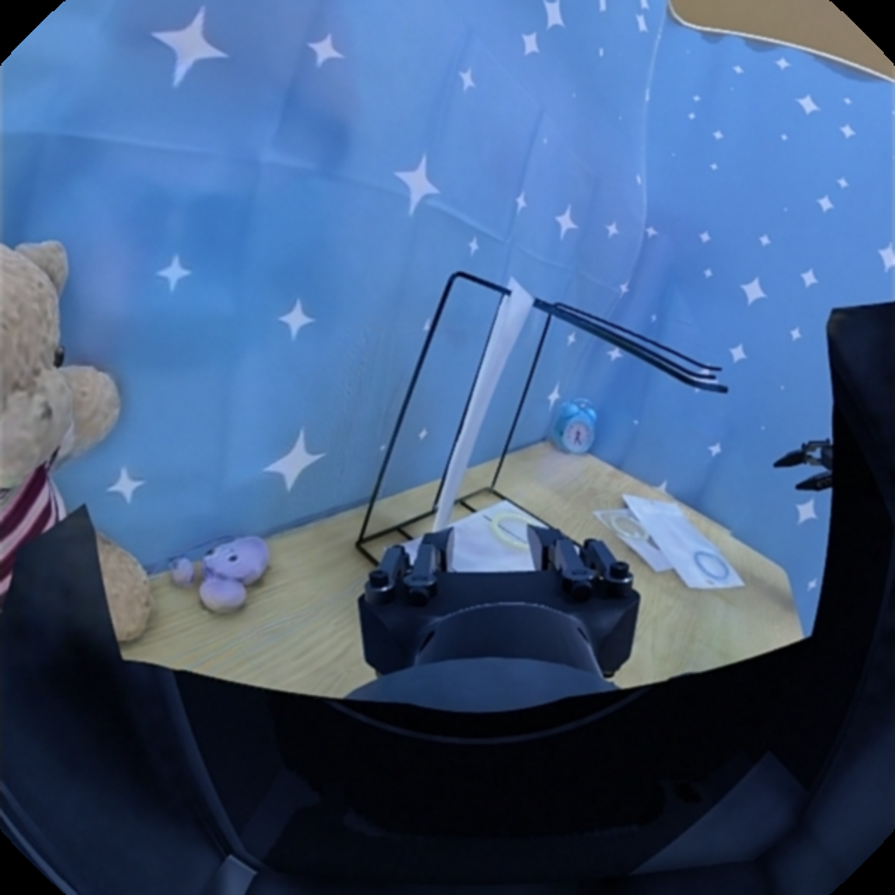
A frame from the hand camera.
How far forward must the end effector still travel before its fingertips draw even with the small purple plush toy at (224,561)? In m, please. Around 0.04 meters to go.
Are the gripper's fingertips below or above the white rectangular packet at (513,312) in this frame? In the frame, the gripper's fingertips are below the white rectangular packet at (513,312).
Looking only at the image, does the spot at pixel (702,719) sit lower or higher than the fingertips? The spot at pixel (702,719) is lower in the image.
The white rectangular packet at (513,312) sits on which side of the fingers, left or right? Right, no doubt.
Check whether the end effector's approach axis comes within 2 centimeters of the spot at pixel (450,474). No.
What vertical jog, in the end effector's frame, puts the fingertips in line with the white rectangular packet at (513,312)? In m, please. It's 0.13 meters up.
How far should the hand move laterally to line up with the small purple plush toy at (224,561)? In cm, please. 22 centimeters left, approximately.
